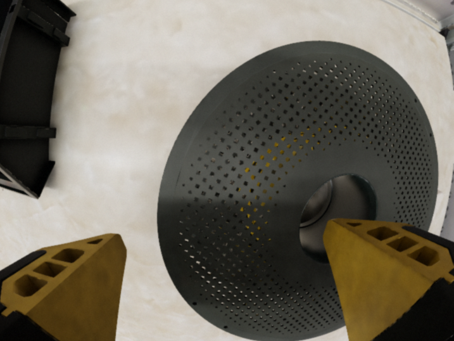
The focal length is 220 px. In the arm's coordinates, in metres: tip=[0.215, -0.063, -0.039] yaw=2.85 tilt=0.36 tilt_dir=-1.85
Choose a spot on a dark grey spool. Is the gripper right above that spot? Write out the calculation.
Dark grey spool: at (369, 165)
Spot straight below the gripper: (227, 229)
Gap right in the picture ~ 0.082 m
Gap up in the picture ~ 0.026 m
Picture right, in the arm's axes = (cos(yaw), sin(yaw)) = (cos(2.85), sin(2.85)) = (-0.958, 0.287)
Picture up, in the arm's axes = (-sin(yaw), cos(yaw)) = (-0.287, -0.958)
Move = gap right * picture right + gap up * picture up = 0.082 * (-0.958, 0.287) + 0.026 * (-0.287, -0.958) = (-0.086, -0.001) m
Target = tip + move = (0.215, -0.063) + (-0.086, -0.001) = (0.129, -0.064) m
Length of the move = sqrt((-0.086)**2 + (-0.001)**2) = 0.086 m
Lined up (within 0.02 m)? 0.086 >= 0.02, so no
